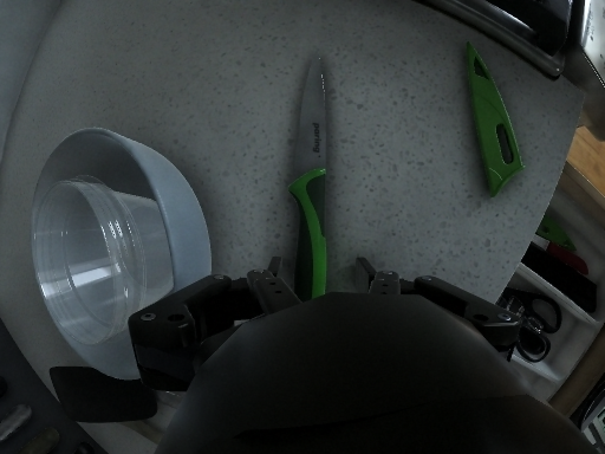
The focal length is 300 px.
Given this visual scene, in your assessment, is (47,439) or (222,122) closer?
(222,122)

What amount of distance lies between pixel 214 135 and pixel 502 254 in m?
0.216

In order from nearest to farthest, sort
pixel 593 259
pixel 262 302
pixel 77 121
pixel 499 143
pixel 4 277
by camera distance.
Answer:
1. pixel 262 302
2. pixel 499 143
3. pixel 77 121
4. pixel 593 259
5. pixel 4 277

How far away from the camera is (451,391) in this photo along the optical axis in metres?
0.024

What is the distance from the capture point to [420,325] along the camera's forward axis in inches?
1.52

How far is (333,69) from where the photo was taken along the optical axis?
17.8 centimetres

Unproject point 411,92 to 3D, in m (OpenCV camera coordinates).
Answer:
(0.070, -0.086, 0.168)

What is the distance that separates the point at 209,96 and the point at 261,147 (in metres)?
0.061

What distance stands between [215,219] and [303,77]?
0.116 meters

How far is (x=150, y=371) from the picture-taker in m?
0.082

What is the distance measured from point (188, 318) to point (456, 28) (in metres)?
0.230

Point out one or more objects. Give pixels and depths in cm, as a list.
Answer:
- black-handled scissors (522, 296): 28.3 cm
- green knife cover (494, 116): 15.1 cm

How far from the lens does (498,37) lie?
14.2cm

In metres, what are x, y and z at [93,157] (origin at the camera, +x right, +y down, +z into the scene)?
(-0.167, -0.056, 0.193)

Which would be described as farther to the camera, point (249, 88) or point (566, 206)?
point (566, 206)

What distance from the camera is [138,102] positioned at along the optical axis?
216 millimetres

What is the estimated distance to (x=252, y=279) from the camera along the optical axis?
127 mm

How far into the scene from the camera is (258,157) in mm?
195
